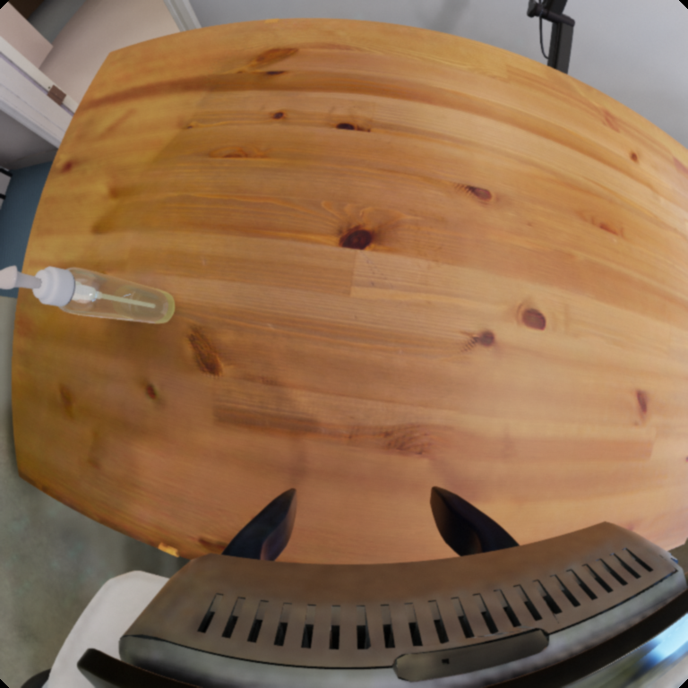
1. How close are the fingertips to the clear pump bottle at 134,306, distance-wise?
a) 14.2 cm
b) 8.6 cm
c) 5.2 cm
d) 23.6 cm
d
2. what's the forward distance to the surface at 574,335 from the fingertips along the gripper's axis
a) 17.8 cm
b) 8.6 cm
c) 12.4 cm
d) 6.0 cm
c
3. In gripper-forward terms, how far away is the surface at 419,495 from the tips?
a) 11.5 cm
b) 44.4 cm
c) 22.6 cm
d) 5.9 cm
a
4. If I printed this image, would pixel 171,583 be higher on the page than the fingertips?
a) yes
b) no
b
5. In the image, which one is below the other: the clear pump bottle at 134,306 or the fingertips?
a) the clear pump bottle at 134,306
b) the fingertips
b
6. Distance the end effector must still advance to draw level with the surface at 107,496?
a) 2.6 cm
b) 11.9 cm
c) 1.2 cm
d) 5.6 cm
b
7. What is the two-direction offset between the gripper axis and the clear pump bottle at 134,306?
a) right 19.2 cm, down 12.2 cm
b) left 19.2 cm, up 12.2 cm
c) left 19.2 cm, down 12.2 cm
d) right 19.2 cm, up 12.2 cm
b
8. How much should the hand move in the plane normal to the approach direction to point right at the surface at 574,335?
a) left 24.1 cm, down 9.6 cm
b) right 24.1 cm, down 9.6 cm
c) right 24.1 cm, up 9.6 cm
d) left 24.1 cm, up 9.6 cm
c
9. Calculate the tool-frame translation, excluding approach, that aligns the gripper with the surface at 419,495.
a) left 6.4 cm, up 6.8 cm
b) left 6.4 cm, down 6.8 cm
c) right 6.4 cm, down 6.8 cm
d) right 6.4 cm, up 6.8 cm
c
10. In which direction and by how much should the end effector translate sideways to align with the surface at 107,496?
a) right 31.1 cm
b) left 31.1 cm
b
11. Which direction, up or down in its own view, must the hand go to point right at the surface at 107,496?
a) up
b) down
b
